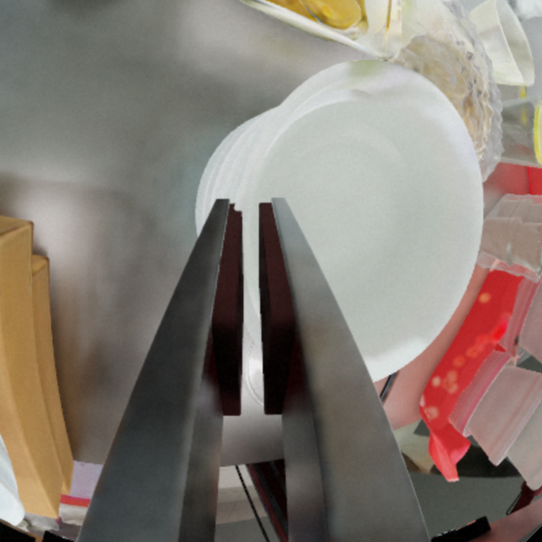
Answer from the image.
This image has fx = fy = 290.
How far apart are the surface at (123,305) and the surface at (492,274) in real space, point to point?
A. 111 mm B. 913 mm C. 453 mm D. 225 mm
C. 453 mm
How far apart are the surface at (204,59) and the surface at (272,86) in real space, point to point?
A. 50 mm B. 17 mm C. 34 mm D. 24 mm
A. 50 mm
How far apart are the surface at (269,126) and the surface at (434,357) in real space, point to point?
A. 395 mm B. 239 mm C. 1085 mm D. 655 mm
A. 395 mm
